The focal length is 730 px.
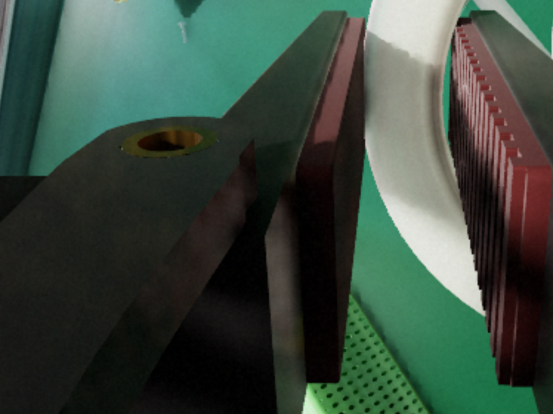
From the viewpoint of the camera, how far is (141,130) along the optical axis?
0.050 metres

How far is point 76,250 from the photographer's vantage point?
35mm

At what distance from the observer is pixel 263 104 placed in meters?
0.072

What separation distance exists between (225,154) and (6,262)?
15 mm

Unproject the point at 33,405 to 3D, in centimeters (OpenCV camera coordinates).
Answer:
(-0.8, 0.6, 2.5)

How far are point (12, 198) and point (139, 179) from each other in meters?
0.015

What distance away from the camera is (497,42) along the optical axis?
93 millimetres

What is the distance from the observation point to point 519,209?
0.187 ft

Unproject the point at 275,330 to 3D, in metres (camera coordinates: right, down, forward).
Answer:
(0.000, 0.008, 0.049)

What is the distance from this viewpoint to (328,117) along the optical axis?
7.0 centimetres

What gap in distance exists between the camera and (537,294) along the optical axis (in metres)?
0.059

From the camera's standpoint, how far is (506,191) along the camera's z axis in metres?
0.059

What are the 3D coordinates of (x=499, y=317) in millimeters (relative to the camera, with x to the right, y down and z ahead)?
(20, 10, 64)

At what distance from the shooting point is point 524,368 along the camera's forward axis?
0.062 metres
